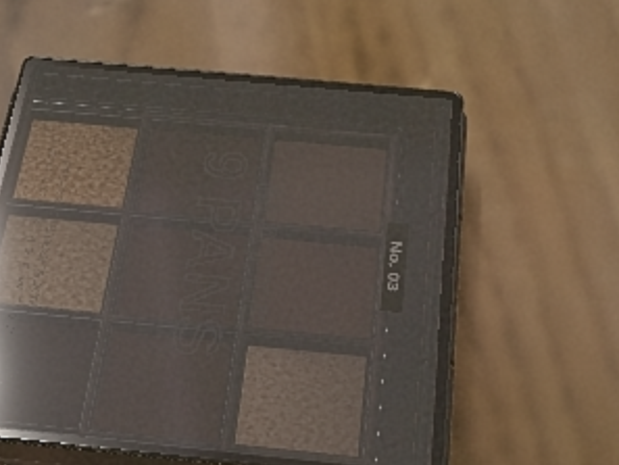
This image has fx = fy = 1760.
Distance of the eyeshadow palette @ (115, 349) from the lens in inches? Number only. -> 9.1
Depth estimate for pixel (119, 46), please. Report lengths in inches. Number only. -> 11.2
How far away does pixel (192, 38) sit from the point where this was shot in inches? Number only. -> 11.3
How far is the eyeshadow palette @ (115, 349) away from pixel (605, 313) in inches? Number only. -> 2.8
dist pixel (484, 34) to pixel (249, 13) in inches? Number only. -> 1.5
